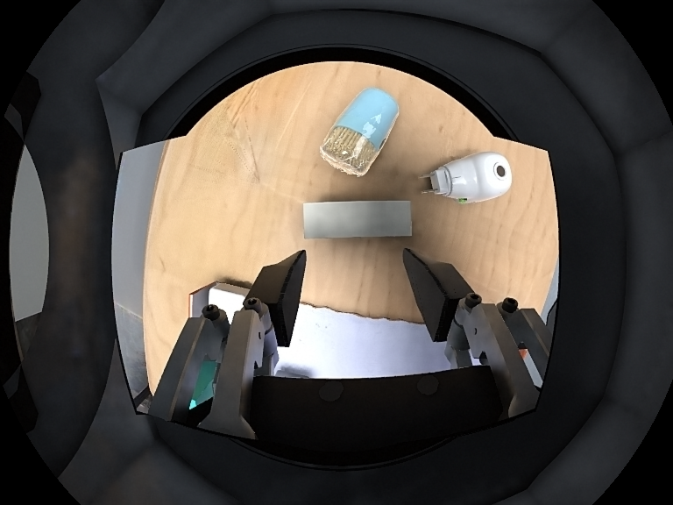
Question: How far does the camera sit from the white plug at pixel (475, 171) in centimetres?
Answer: 15.8 centimeters

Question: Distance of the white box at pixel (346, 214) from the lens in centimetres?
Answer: 15.8 centimeters

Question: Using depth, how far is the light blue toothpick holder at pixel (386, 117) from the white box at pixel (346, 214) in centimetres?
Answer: 8.5 centimeters

